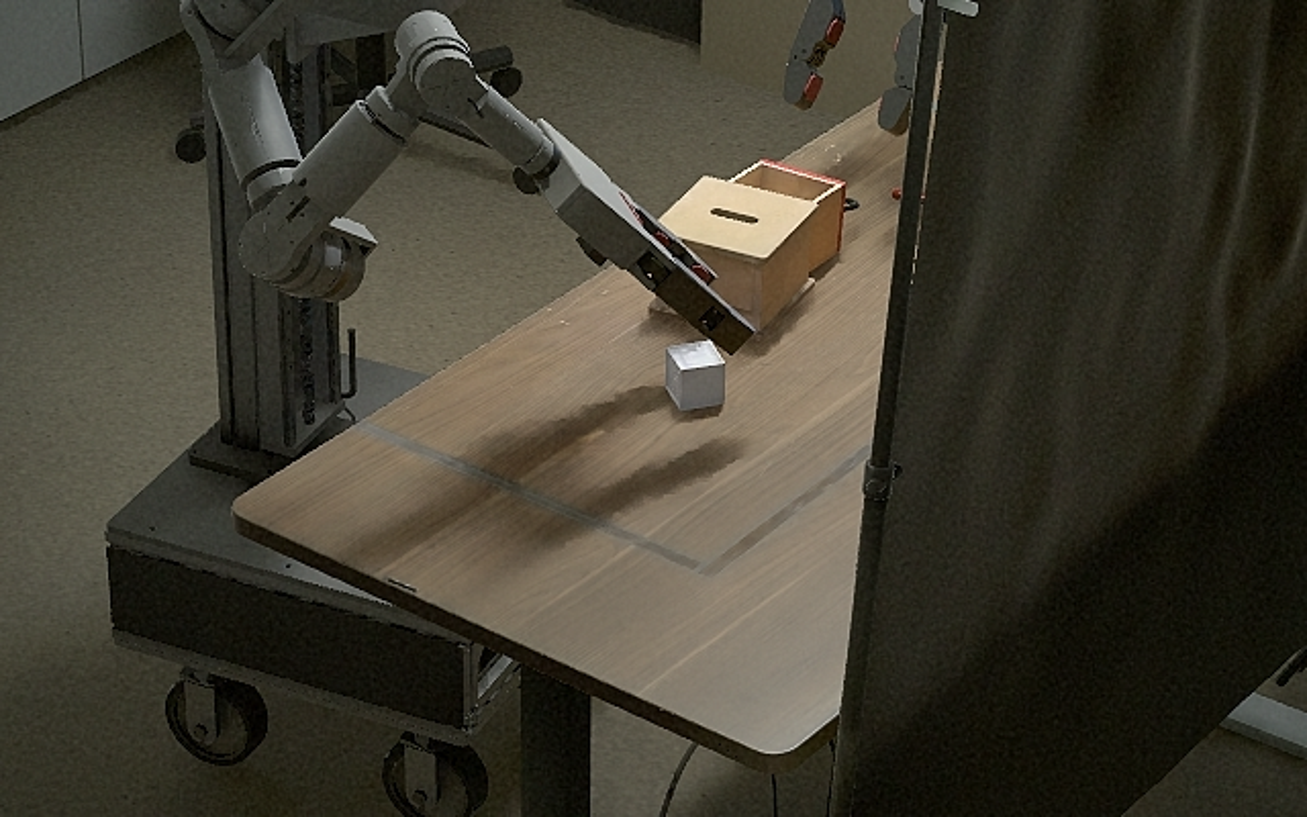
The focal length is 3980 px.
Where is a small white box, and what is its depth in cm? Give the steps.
Location: (693, 372)
Edges: (695, 343), (695, 407)
Size in pixels = 407 - 343 = 64 px
Physical size: about 7.4 cm
Distance = focal length * physical size / size in pixels = 3980 * 7.4 / 64 = 460.2 cm
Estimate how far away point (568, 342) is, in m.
4.58
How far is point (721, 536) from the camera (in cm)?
423.5
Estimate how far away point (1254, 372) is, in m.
4.51
